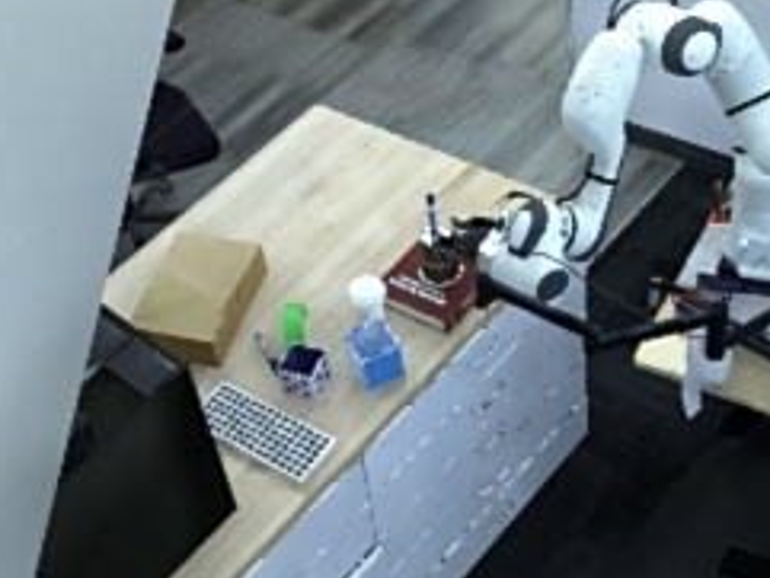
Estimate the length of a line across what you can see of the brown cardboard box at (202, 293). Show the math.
True size ≈ 22.9 cm
Endpoints: (157, 270), (245, 315)
Size in the image = √((245 − 157)² + (315 − 270)²) = 99 px
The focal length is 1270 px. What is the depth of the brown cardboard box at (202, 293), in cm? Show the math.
Depth = focal length × true size / size in the image = 1270 × 22.9 / 99 = 293.8 cm
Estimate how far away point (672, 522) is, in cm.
321.6
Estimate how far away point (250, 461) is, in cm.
251.7
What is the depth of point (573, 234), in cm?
229.6
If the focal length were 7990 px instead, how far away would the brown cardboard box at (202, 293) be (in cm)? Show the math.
Depth = focal length × true size / size in the image = 7990 × 22.9 / 99 = 1848.2 cm
